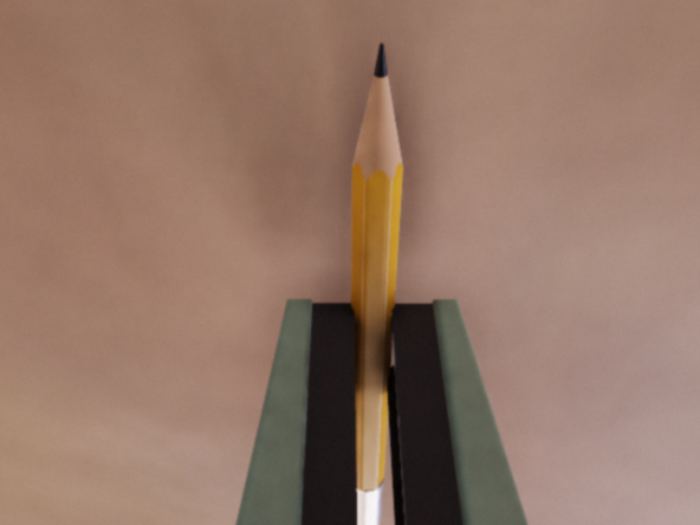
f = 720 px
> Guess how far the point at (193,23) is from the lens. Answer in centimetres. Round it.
about 11 cm
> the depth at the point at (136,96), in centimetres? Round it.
about 12 cm
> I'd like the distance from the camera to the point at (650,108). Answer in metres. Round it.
about 0.12 m
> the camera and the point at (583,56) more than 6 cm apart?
yes
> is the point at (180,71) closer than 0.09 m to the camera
no
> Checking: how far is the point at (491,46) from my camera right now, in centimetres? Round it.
about 12 cm
